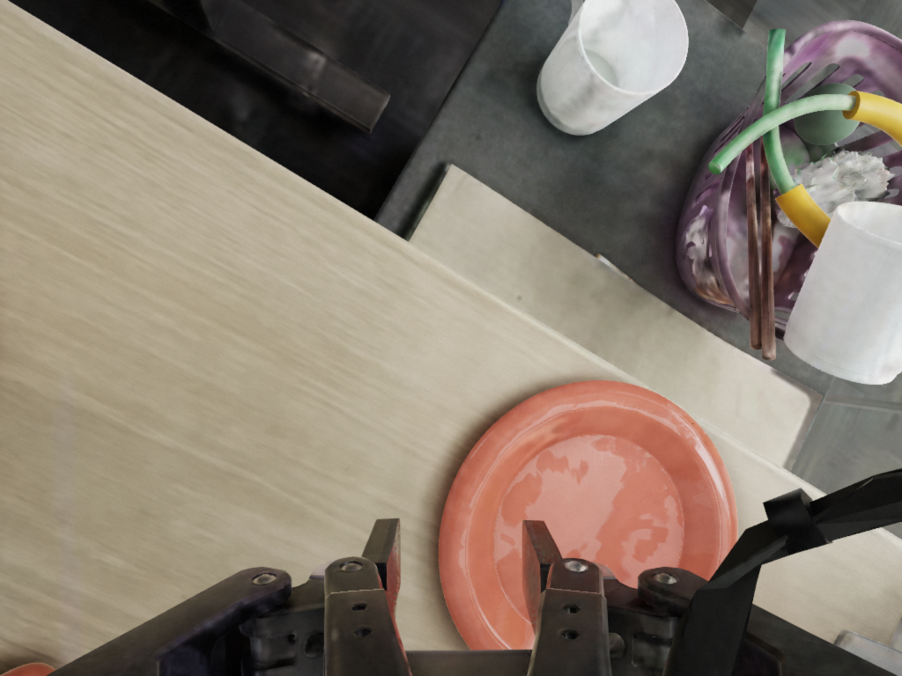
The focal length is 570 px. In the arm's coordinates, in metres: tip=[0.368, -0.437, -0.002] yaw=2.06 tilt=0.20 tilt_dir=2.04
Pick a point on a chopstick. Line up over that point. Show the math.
Chopstick: at (755, 308)
Spot straight below the gripper: (428, 495)
Offset right in the picture: about 0.219 m
Offset up in the picture: about 0.081 m
Picture right, in the arm's axes = (cos(yaw), sin(yaw)) = (cos(2.06), sin(2.06)) = (-0.470, 0.883)
Picture up, in the arm's axes = (-sin(yaw), cos(yaw)) = (-0.883, -0.470)
Move = offset right * picture right + offset up * picture up = 0.219 * (-0.470, 0.883) + 0.081 * (-0.883, -0.470) = (-0.174, 0.155) m
Target = tip + move = (0.368, -0.437) + (-0.174, 0.155) = (0.194, -0.282) m
Distance to move = sqrt((-0.174)^2 + 0.155^2) = 0.233 m
Lined up already (within 0.02 m)? 0.233 >= 0.02, so no
